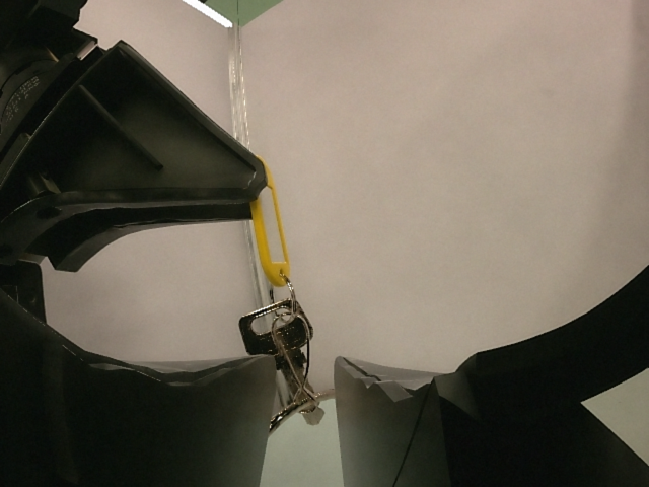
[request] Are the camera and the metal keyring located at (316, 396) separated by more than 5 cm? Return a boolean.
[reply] true
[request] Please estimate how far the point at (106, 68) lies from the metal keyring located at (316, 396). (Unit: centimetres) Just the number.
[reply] 14.2
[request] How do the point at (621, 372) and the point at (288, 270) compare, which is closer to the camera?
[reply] point at (621, 372)
